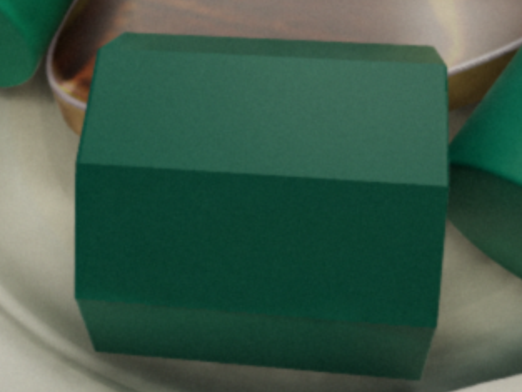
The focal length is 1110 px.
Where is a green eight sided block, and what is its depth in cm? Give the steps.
Position in the image: (234, 204)
Opposite edges: (75, 197), (446, 213)
Span in the image = √((446 − 75)² + (213 − 197)²) = 371 px
True span ≈ 4.0 cm
Depth = focal length × true span / span in the image = 1110 × 4.0 / 371 = 12.0 cm
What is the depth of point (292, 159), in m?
0.118
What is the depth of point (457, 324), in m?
0.146
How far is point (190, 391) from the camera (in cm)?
13.6
